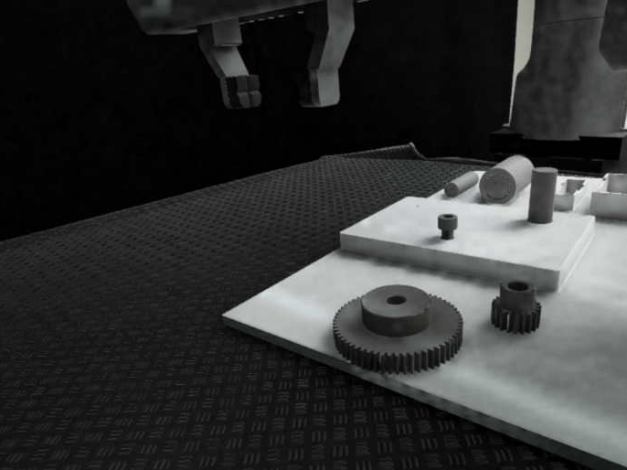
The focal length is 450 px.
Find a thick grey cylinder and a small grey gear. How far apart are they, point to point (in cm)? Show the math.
Thick grey cylinder: pixel (519, 175), depth ~ 40.4 cm
Small grey gear: pixel (506, 307), depth ~ 22.0 cm
Gap in the image plane ~ 12.9 cm
Depth gap = 40.4 - 22.0 = 18.4 cm
Total distance = sqrt(gap in the image plane**2 + depth gap**2) = sqrt(12.9**2 + 18.4**2) = 22.5 cm
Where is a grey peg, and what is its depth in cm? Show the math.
Pixel: (544, 200)
Edges: (540, 224), (545, 167)
Span in the image = sqrt((545 - 540)**2 + (224 - 167)**2) = 57 px
True span ~ 3.8 cm
Distance from the camera = focal length * true span / span in the image = 450 * 3.8 / 57 = 30.0 cm
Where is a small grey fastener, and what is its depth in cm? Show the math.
Pixel: (450, 220)
Edges: (447, 213), (447, 240)
Span in the image = 240 - 213 = 27 px
True span ~ 1.8 cm
Distance from the camera = focal length * true span / span in the image = 450 * 1.8 / 27 = 30.0 cm
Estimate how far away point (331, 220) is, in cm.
42.7
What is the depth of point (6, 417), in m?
0.20
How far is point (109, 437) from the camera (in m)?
0.19
